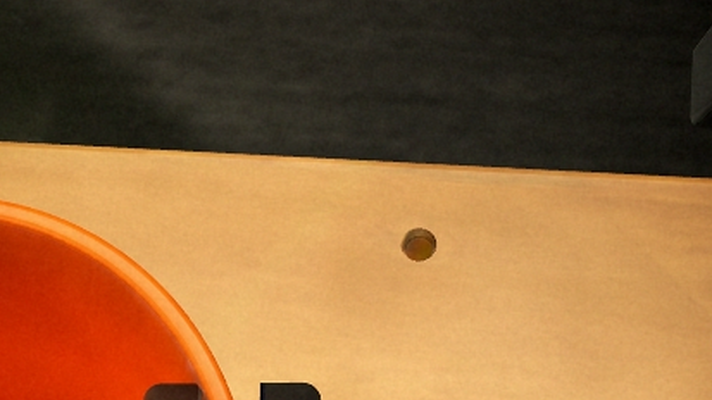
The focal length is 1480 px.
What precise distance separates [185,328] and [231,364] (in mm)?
220

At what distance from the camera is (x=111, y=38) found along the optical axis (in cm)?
127.5

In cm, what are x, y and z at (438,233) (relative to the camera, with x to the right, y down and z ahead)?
(2.1, 0.9, 38.9)

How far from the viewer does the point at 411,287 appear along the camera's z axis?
0.38 m

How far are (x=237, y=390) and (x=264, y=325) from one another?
19 millimetres

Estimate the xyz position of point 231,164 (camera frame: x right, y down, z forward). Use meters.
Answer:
(-0.034, -0.010, 0.401)

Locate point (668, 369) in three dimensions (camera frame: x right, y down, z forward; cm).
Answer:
(7.7, 4.2, 37.1)

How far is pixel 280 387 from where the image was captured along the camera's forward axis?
0.16 meters

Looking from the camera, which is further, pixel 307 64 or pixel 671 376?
pixel 307 64

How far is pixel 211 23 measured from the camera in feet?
4.18

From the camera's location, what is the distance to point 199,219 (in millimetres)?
395

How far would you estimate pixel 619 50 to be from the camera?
1.24 meters

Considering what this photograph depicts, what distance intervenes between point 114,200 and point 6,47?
0.92 metres

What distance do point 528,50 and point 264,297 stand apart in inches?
34.85

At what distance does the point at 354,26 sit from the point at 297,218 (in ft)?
2.90

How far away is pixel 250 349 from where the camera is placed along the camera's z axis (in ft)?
1.25

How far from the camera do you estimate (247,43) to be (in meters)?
1.26

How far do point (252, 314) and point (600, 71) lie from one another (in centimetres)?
88.6

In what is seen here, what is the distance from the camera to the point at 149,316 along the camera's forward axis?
16.8 centimetres
